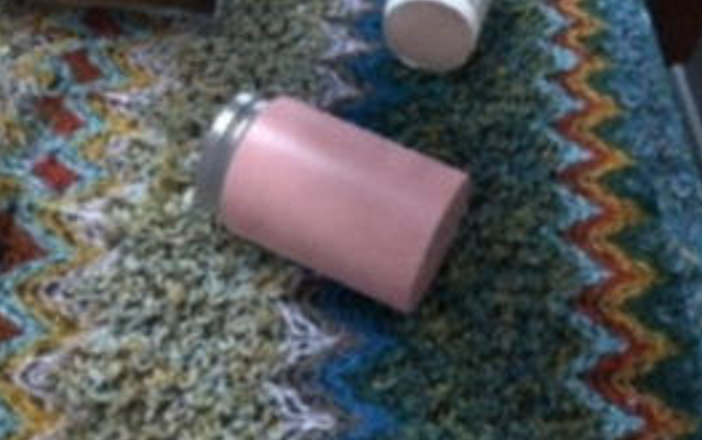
**Question:** depth check: the pink cup at (308, 158) vs the spot at (628, 177), which is farther
**Answer:** the spot at (628, 177)

**Question:** Give me the depth of the spot at (561, 409). (Unit: centimetres)
**Answer:** 34.4 cm

**Question:** Depth of the spot at (372, 4) from the viewer? (Unit: centimetres)
**Answer:** 53.1 cm

**Question:** Roughly how far is the spot at (628, 177) from the pink cup at (308, 158) in the actual scene? (Unit: centimetres)
**Answer:** 20.5 cm

**Question:** How far from the spot at (316, 140) is the spot at (372, 4)? (Unit: centimetres)
**Answer:** 21.4 cm

**Question:** Camera distance of the spot at (316, 140)? (Unit: centimetres)
**Answer:** 34.6 cm

**Question:** The spot at (561, 409) and the spot at (455, 294): distance? (Unit: centimetres)
**Answer:** 7.3 cm

**Question:** What's the depth to the spot at (455, 294)? (Unit: centimetres)
**Answer:** 38.1 cm

